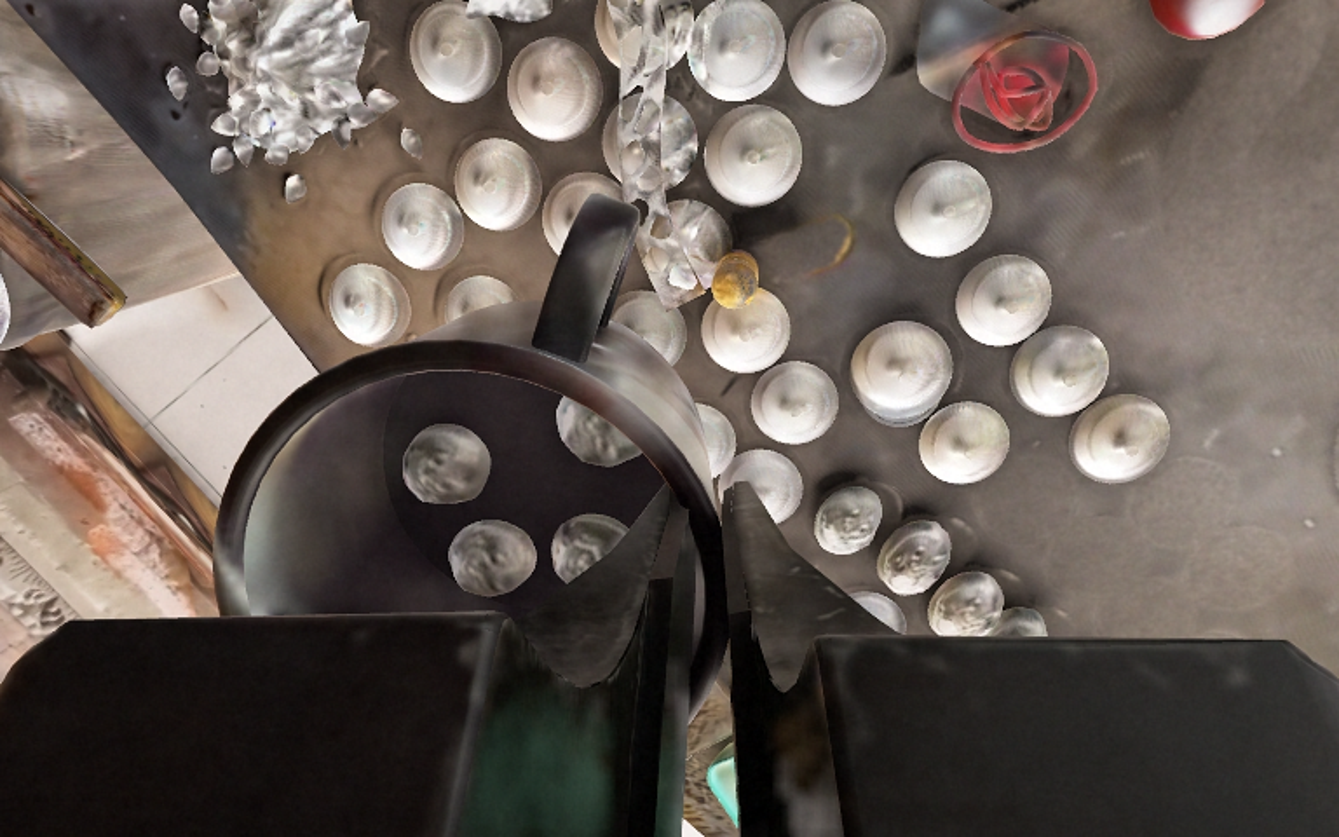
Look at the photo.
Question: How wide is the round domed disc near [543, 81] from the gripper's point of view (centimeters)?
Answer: 2.9 cm

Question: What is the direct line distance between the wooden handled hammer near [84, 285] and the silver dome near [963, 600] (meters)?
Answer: About 0.462 m, straight-line.

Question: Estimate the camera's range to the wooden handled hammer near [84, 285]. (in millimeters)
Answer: I'd estimate 444 mm.

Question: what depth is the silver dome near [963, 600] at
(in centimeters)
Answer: Its depth is about 28.3 cm.

